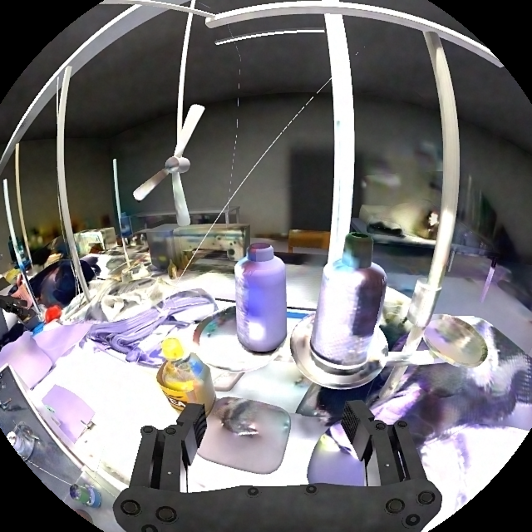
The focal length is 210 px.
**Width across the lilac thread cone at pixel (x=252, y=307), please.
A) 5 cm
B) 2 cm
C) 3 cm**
A

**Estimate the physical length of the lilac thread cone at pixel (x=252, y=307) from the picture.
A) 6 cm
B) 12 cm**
B

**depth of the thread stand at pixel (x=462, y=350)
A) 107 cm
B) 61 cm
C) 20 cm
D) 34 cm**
C

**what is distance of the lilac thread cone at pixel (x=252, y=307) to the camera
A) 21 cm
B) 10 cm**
A

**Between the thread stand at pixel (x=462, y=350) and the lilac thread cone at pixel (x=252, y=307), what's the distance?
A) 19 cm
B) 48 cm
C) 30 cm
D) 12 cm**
C

